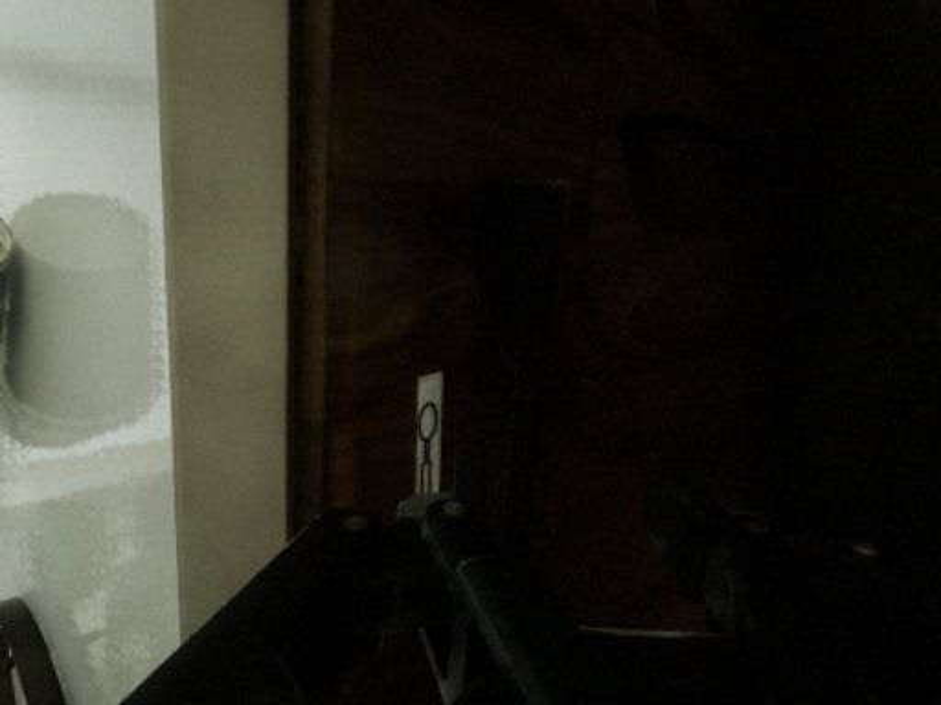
how much further forward from the fingertips to the surface at x=576, y=480
Round it.
=> 19 centimetres
If the end effector wanted to touch the surface at x=118, y=252, how should it shift along each of its own axes? Round it.
=> 14 centimetres to the left, 6 centimetres up, 4 centimetres forward
What is the current distance between the fingertips and the surface at x=436, y=210? Round it.
=> 11 centimetres
For the surface at x=576, y=480, what's the left/right correction for the gripper? Round it.
=> 5 centimetres to the right
